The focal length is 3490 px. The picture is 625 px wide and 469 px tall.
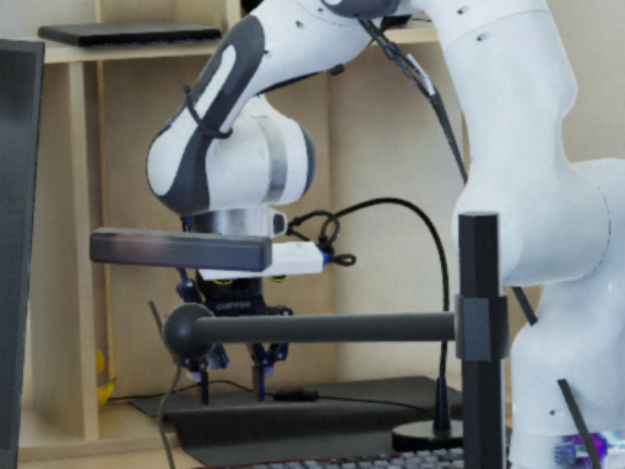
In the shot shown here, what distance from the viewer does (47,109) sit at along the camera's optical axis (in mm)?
4241

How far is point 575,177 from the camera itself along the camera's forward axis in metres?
3.247

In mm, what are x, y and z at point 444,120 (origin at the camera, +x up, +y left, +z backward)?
(111, -130, -3419)

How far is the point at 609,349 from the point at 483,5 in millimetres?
345

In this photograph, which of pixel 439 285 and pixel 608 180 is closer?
pixel 608 180

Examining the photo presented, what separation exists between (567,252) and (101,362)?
49.93 inches

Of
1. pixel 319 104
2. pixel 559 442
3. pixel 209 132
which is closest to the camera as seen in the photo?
pixel 559 442

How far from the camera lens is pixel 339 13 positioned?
11.118ft

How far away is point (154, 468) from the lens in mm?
4089

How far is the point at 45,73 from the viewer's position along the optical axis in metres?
4.235

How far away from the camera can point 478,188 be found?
3218mm

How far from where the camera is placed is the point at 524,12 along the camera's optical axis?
3292 millimetres

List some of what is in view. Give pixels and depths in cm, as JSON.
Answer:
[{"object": "black flat slab", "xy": [107, 36], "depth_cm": 411.9}, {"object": "thin black cable", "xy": [278, 395], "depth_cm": 439.7}]

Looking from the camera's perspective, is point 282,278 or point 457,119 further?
point 457,119

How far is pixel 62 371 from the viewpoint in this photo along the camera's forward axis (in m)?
4.259

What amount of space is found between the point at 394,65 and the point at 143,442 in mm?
674

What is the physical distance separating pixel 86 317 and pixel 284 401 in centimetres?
34.6

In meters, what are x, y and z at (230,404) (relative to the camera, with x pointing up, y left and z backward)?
(-0.214, 0.103, -4.383)
